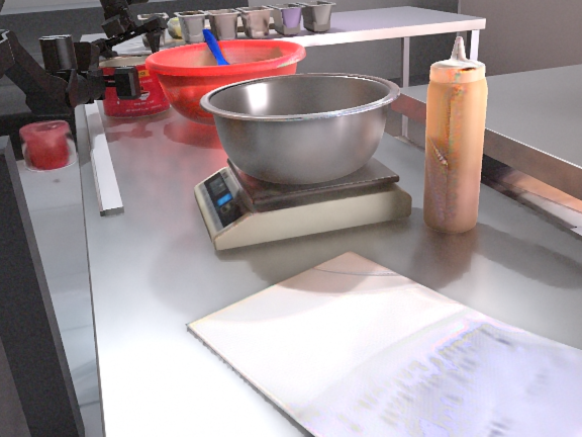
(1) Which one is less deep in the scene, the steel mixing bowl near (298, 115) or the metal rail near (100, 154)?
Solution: steel mixing bowl
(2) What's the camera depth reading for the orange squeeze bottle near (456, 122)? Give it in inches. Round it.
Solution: 26
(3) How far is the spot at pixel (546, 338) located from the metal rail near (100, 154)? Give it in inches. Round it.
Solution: 31
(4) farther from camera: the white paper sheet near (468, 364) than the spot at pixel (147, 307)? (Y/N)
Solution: N
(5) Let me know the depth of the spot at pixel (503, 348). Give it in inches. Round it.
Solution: 19
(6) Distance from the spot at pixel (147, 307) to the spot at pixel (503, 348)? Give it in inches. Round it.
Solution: 13
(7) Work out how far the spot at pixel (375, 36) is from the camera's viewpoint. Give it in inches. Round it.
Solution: 89
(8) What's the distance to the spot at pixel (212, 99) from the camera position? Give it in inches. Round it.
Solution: 29
